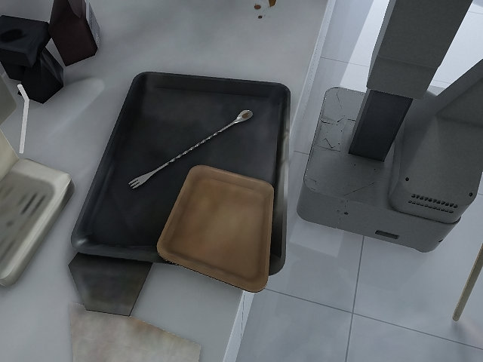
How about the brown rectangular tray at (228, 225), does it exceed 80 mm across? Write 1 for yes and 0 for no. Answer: 1
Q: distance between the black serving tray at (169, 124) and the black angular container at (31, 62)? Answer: Around 269 mm.
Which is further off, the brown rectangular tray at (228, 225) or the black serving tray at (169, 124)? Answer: The black serving tray.
